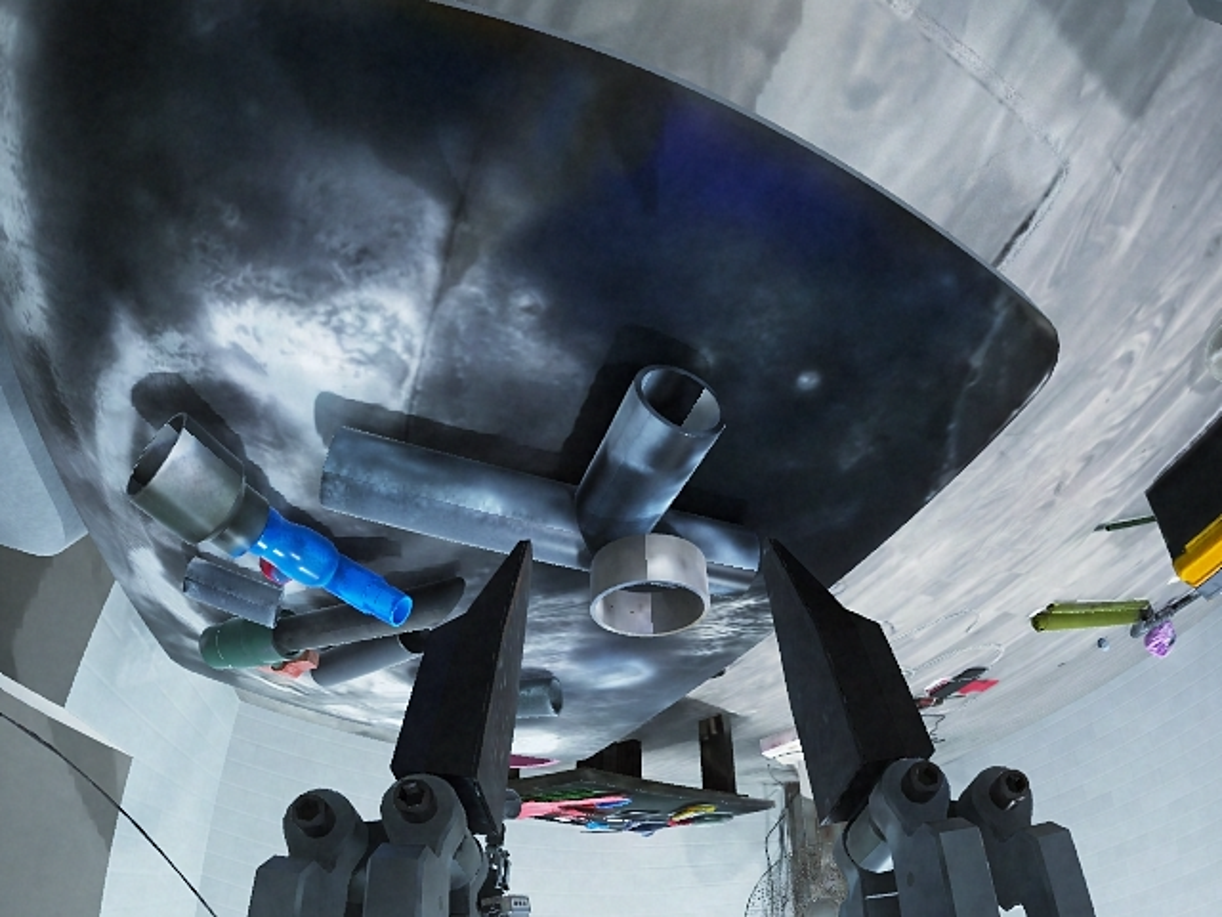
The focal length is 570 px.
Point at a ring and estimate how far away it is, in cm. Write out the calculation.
Pixel: (692, 608)
Edges: (590, 584), (708, 584)
Size in pixels = 708 - 590 = 118 px
Physical size ~ 4.2 cm
Distance from the camera = focal length * physical size / size in pixels = 570 * 4.2 / 118 = 20.3 cm
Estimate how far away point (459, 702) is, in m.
0.073
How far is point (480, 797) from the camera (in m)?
0.066
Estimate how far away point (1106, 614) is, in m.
0.963
